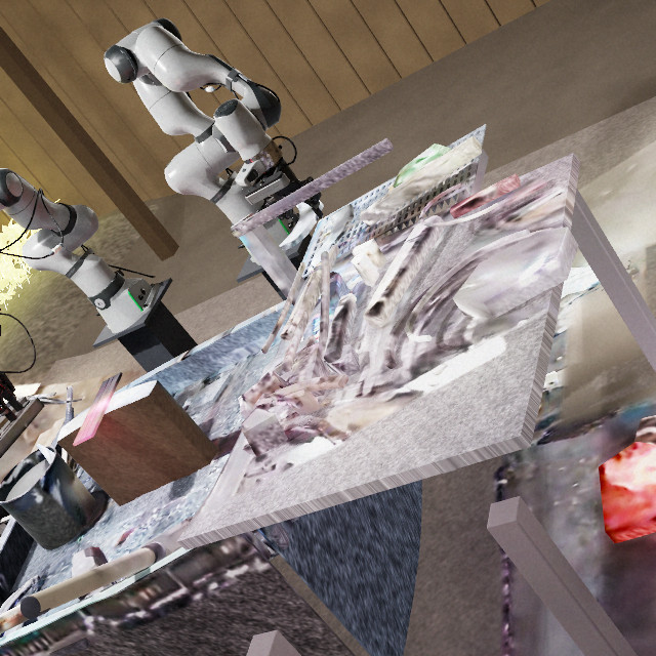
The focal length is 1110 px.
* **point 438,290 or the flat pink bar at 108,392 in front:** point 438,290
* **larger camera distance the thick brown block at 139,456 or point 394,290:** the thick brown block at 139,456
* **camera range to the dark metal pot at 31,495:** 9.2ft
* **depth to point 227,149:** 8.9ft
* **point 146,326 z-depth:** 11.3ft
